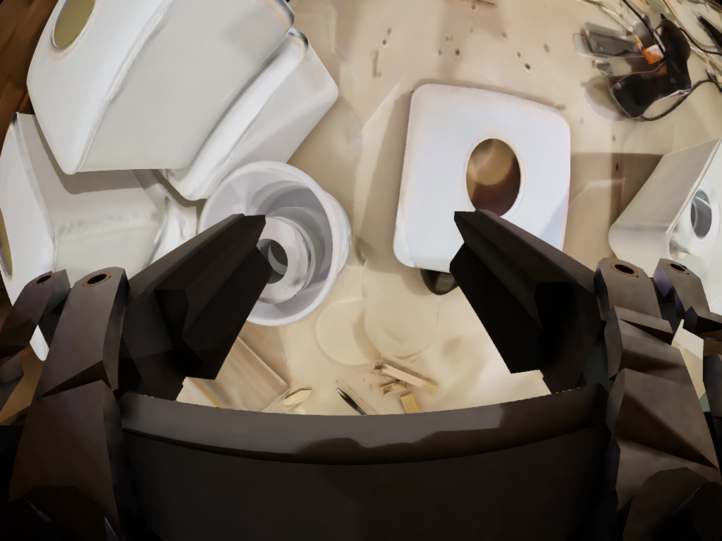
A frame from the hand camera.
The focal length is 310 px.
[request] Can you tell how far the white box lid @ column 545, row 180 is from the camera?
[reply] 17.4 cm
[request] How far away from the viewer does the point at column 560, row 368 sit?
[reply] 5.0 cm
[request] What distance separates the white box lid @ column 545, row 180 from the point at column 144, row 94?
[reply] 22.7 cm
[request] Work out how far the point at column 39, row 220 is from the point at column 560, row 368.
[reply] 19.4 cm
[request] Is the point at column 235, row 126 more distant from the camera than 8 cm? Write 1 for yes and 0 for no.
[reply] 1
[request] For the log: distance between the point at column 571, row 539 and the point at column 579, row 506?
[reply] 0.5 cm
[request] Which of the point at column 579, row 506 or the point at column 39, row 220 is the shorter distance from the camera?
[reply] the point at column 579, row 506
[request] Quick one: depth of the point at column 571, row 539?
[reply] 1.4 cm
